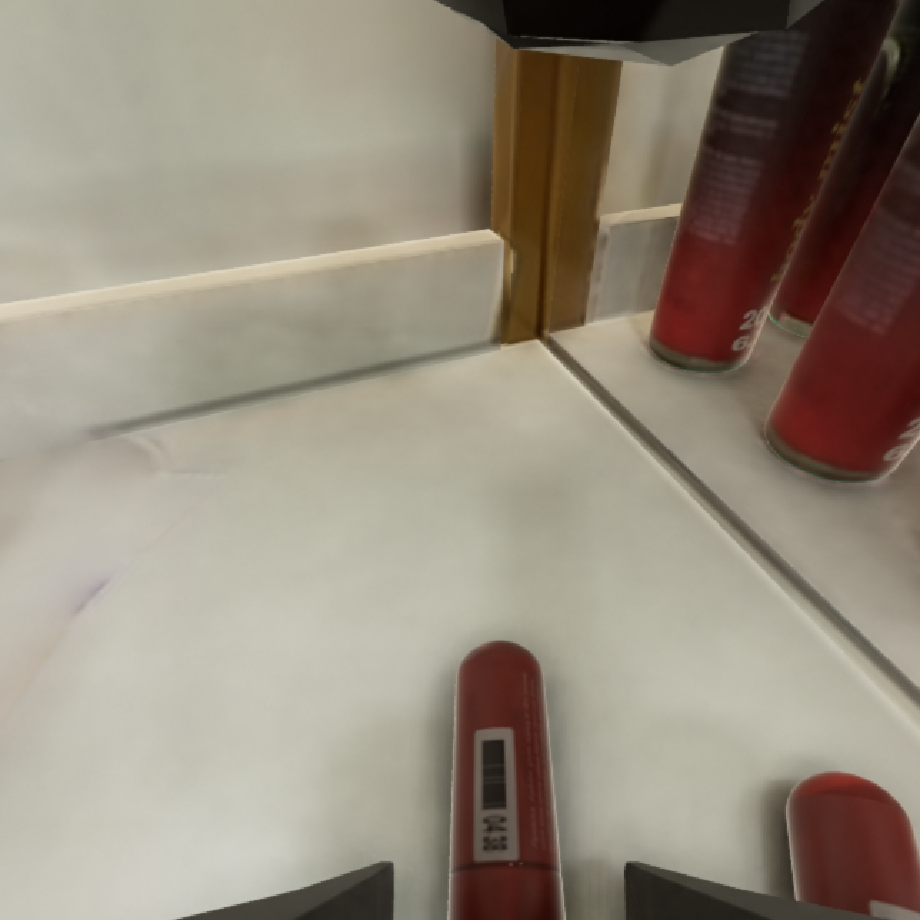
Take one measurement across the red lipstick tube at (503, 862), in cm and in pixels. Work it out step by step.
True size ≈ 2.1 cm
Edge pixels: (450, 862), (559, 862)
Size in pixels = 559 − 450 = 109 px
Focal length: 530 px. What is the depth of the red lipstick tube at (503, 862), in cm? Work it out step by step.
Depth = focal length × true size ÷ size in pixels = 530 × 2.1 ÷ 109 = 10.2 cm
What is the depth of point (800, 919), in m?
0.051
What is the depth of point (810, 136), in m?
0.174
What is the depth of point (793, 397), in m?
0.189
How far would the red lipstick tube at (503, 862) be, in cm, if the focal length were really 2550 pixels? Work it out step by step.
Depth = focal length × true size ÷ size in pixels = 2550 × 2.1 ÷ 109 = 49.1 cm
